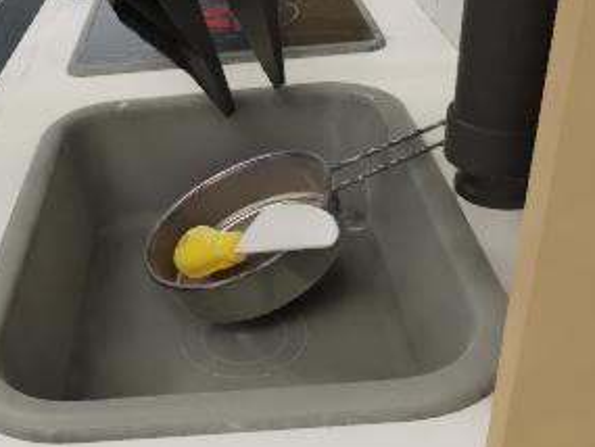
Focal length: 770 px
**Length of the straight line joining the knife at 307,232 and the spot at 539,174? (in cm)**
It comes to 15.5 cm.

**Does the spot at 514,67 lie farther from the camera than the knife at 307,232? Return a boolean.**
False

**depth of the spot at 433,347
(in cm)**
30.1 cm.

